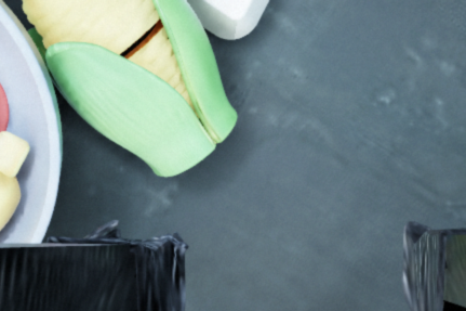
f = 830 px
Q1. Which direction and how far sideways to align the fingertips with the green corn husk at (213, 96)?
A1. Left: 29mm.

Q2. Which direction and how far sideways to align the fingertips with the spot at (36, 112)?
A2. Left: 86mm.

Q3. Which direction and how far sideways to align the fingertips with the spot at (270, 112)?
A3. Left: 13mm.

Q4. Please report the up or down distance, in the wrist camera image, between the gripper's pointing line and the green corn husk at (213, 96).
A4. Up: 3mm.

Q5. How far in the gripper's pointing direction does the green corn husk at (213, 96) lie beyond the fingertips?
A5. Approximately 117mm.

